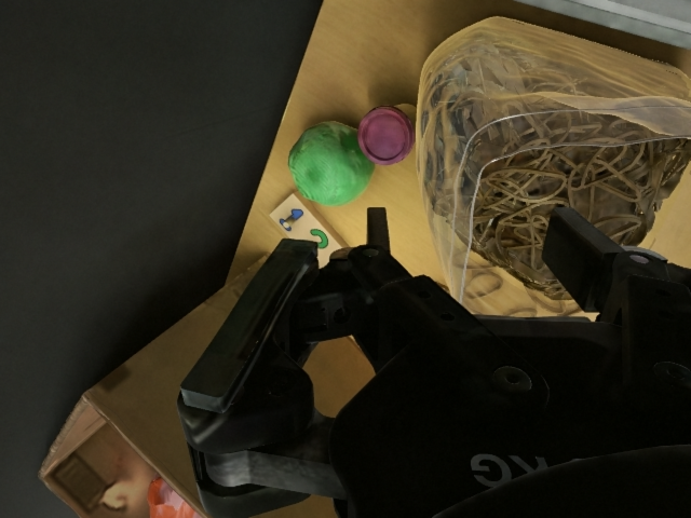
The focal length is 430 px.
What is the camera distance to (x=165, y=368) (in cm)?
39.9

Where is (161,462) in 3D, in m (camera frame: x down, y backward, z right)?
(0.170, -0.356, -0.154)

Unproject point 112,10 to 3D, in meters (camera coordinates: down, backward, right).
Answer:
(-0.153, -0.261, -0.143)

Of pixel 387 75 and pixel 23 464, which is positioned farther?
pixel 23 464

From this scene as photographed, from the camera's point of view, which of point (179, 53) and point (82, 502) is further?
point (82, 502)

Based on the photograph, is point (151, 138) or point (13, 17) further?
point (151, 138)

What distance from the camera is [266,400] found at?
7.3cm

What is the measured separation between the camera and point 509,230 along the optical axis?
0.266 meters

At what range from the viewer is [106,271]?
0.424 metres

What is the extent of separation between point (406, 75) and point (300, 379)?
359mm

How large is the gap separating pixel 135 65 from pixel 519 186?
0.272 meters

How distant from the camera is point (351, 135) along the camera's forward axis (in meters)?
0.389

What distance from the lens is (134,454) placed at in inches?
25.96

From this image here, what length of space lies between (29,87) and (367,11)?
0.263 m

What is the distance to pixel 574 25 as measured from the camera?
0.309 meters

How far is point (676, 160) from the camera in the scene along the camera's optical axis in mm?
231

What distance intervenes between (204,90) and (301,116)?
0.103 meters
